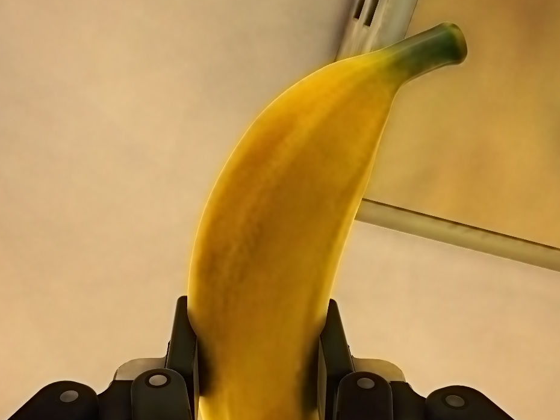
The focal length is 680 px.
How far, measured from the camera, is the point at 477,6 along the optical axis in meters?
0.220

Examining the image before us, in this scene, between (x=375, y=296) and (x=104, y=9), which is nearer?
(x=104, y=9)

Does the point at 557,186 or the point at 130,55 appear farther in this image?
the point at 130,55

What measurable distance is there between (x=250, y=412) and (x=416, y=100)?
118 mm

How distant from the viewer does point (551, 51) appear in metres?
0.227

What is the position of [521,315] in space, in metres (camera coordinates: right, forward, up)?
(0.114, 0.330, -0.050)

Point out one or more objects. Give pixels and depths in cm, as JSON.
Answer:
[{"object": "yellow banana", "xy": [267, 366], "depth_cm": 16.7}]

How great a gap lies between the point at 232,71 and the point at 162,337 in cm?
13.1

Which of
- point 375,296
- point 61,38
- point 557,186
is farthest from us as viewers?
point 375,296

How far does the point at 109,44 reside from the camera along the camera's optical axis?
0.881 feet

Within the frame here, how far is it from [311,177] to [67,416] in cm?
7.3

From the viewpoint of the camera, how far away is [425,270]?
0.317 m

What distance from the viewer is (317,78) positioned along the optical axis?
0.540 feet

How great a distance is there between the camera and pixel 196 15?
0.267 m

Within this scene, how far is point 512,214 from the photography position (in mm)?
249

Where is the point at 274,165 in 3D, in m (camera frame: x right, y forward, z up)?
(-0.001, 0.153, 0.010)

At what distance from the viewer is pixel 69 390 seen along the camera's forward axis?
0.146 meters

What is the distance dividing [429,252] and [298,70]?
10.3cm
